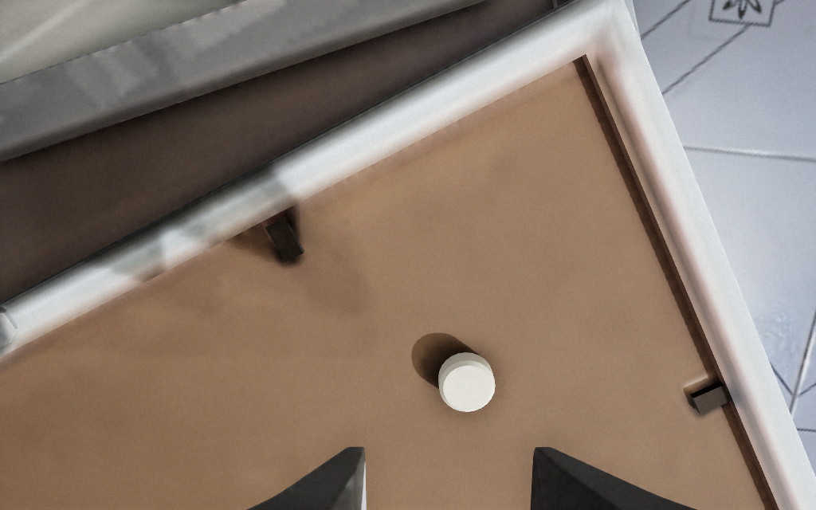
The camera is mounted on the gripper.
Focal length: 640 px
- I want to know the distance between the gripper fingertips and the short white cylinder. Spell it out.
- thirty millimetres
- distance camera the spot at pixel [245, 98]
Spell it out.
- one hundred fifty-two millimetres
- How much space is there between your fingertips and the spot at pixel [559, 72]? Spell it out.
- seventy-seven millimetres
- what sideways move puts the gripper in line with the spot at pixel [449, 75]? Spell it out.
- right: one millimetre
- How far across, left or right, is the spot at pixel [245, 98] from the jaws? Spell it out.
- left: forty-five millimetres
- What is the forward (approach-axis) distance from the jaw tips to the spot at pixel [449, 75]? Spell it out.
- thirty-one millimetres
